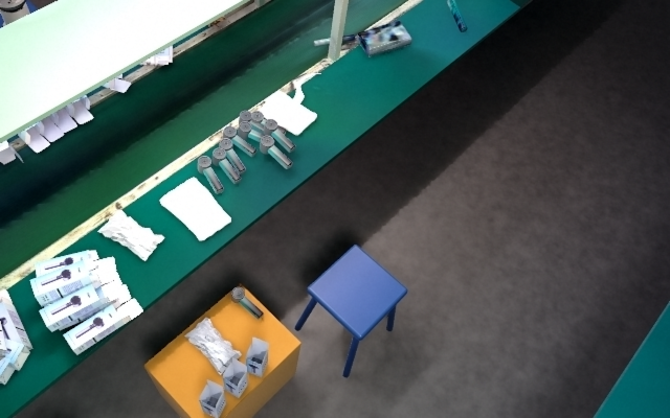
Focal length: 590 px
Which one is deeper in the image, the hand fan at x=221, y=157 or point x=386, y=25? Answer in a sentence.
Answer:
For point x=386, y=25 versus the hand fan at x=221, y=157, the deeper object is point x=386, y=25.
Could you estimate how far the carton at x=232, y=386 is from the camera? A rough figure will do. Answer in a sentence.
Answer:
As far as I can tell, the carton at x=232, y=386 is 6 feet from the camera.
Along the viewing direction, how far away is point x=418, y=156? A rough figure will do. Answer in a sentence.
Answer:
Seen from the camera, point x=418, y=156 lies at a depth of 11 feet.
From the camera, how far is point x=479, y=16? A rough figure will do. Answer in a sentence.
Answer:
The distance between the lens and point x=479, y=16 is 9 feet.
